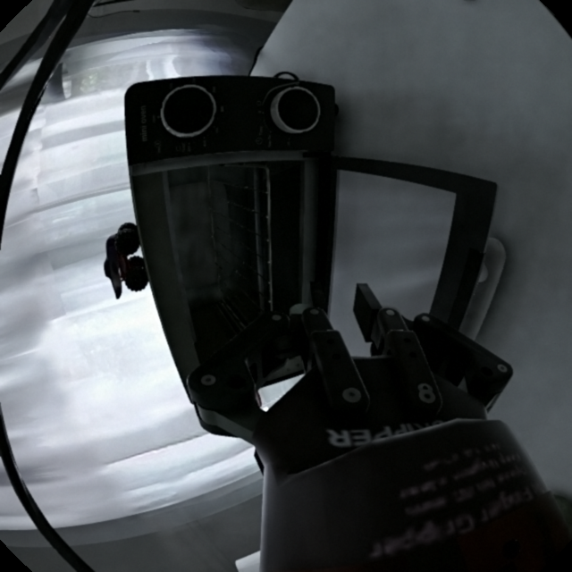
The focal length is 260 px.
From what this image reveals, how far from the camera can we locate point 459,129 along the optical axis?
0.14m

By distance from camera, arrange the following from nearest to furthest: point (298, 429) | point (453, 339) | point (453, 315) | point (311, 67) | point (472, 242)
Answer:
point (298, 429) → point (453, 339) → point (472, 242) → point (453, 315) → point (311, 67)

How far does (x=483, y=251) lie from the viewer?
0.12 metres

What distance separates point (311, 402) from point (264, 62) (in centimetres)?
45.2

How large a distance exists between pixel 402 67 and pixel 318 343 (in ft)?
0.75

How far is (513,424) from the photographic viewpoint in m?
0.14

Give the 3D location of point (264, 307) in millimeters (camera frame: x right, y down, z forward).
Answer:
(-35, 35, 419)

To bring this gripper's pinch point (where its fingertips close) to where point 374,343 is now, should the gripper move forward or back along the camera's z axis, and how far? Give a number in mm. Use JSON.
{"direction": "back", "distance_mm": 33}

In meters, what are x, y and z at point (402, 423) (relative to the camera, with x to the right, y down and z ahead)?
(0.036, 0.042, 0.068)

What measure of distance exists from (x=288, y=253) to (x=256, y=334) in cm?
25.6

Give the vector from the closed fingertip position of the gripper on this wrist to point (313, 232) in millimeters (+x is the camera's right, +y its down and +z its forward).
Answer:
(-5, -62, 103)

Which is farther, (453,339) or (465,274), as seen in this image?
(465,274)

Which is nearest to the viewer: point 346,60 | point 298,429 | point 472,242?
point 298,429

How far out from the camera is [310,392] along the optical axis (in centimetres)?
8.2

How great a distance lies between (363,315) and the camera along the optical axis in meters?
0.15

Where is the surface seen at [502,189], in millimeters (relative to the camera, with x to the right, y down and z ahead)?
(146, -65, 127)

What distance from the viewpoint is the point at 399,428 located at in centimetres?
6.6

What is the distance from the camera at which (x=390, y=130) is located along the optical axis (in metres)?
0.19

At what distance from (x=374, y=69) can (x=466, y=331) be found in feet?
0.79

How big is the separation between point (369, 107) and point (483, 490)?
0.879ft

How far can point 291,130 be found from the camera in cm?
18.9

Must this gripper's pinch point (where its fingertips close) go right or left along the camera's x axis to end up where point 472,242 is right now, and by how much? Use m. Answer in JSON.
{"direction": "right", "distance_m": 0.074}

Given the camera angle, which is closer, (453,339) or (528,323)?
(453,339)

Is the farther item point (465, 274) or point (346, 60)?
point (346, 60)

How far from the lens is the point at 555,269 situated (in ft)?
0.35

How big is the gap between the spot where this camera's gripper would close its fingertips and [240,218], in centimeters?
31.1

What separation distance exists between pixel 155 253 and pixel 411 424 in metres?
0.23
